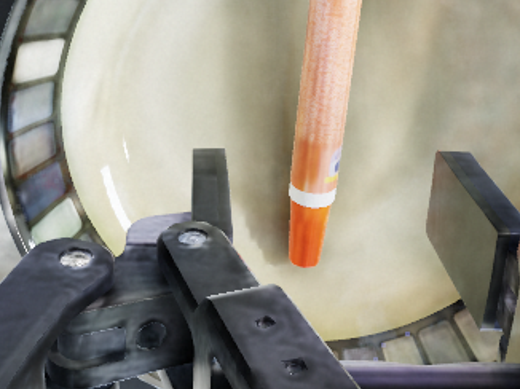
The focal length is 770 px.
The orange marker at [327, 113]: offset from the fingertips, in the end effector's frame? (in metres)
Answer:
right 0.013; down 0.011; forward 0.073
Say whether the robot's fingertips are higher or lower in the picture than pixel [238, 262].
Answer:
Higher
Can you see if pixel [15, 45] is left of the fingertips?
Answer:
Yep
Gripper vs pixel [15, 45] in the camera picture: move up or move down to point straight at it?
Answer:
up
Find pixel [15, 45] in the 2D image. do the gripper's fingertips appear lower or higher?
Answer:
Lower
